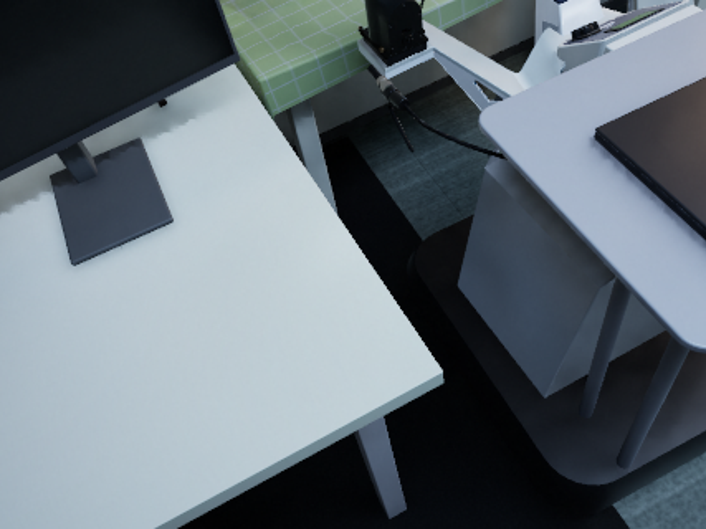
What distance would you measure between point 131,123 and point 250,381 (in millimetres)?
541

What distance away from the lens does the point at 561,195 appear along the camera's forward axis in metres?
0.77

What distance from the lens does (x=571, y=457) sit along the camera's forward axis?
1197 mm

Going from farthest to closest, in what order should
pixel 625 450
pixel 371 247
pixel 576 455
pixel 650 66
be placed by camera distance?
pixel 371 247 > pixel 576 455 > pixel 625 450 > pixel 650 66

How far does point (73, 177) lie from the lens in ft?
3.15

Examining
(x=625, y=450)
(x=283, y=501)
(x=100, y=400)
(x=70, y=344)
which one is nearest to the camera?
(x=100, y=400)

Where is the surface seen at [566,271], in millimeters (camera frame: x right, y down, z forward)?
(350, 12, 1055)

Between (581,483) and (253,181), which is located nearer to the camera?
(253,181)

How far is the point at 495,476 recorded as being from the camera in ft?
4.51

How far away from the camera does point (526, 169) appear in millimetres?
797

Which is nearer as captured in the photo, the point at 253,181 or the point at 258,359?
the point at 258,359

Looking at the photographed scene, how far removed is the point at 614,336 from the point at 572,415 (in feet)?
0.99

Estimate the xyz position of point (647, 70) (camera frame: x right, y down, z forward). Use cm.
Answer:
(39.6, -26.2, 86.8)

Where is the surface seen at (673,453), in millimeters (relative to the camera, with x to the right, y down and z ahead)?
(592, 350, 1192)

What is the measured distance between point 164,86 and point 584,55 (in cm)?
62.9

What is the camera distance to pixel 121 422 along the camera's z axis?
742mm

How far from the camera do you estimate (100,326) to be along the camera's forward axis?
2.706ft

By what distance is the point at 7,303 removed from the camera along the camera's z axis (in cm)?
86.8

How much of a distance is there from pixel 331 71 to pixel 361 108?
0.91 meters

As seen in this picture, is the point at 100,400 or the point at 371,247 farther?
the point at 371,247

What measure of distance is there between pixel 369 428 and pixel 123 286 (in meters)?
0.41

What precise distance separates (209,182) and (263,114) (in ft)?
0.51

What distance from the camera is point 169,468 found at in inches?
27.62
